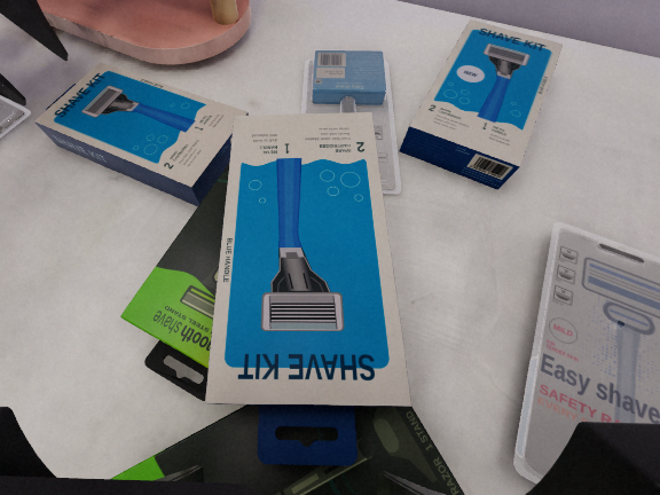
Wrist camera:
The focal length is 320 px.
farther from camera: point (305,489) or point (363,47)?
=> Point (363,47), by depth.
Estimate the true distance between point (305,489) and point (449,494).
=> Close to 7.4 centimetres.
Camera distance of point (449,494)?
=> 17.4 centimetres or so.
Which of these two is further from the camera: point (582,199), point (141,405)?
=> Point (582,199) is more distant.
